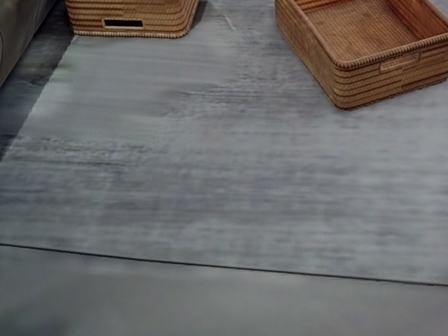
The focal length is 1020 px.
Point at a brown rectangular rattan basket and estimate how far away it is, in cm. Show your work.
Pixel: (338, 25)
Edge pixels: (292, 49), (434, 5)
Size in the image = √((434 - 292)² + (49 - 5)²) = 149 px
Real size ≈ 33.9 cm
Distance from the camera = focal length × real size / size in the image = 1020 × 33.9 / 149 = 232.1 cm
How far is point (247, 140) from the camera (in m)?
2.17
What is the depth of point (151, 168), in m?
2.12
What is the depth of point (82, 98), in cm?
230.8
